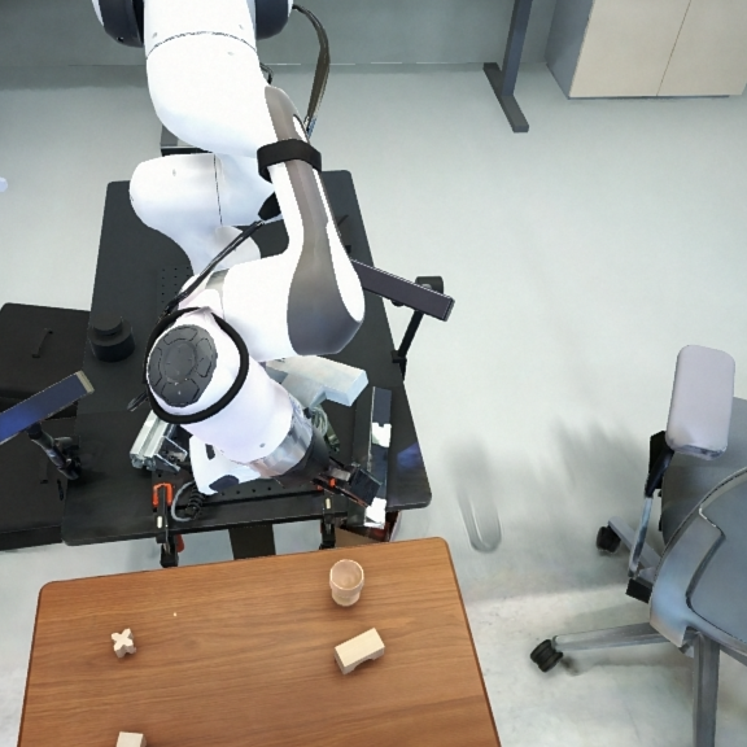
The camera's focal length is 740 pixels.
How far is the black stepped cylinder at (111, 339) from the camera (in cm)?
139.5
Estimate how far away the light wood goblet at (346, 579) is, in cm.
109.4
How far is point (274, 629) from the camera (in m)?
1.036
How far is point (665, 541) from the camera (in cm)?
142.8
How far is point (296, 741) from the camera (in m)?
0.939
